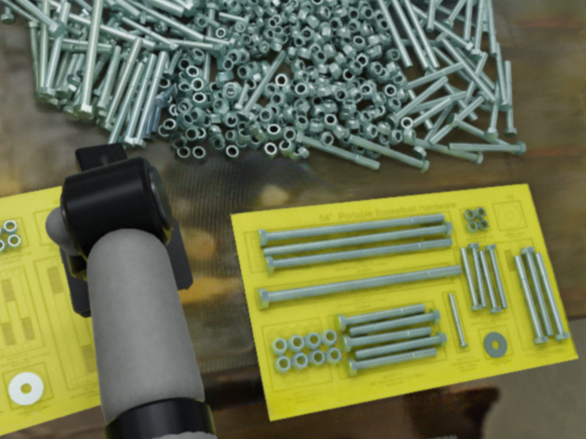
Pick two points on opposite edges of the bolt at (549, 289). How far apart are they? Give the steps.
True size ~ 10.6 cm
Edge pixels: (540, 252), (563, 339)
Apparent size = sqrt((563 - 540)**2 + (339 - 252)**2) = 90 px
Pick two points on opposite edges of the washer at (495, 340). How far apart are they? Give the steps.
True size ~ 3.1 cm
Edge pixels: (495, 331), (495, 358)
Apparent size = 358 - 331 = 27 px
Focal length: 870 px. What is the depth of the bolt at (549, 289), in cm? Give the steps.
Distance = focal length * true size / apparent size = 870 * 10.6 / 90 = 102.5 cm
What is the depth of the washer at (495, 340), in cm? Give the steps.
Distance = focal length * true size / apparent size = 870 * 3.1 / 27 = 99.9 cm
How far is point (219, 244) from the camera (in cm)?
91.9
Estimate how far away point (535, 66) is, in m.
1.150
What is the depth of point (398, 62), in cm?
107.6
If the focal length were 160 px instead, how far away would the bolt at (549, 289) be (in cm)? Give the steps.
Distance = focal length * true size / apparent size = 160 * 10.6 / 90 = 18.8 cm
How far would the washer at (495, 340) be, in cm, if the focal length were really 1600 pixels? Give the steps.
Distance = focal length * true size / apparent size = 1600 * 3.1 / 27 = 183.7 cm
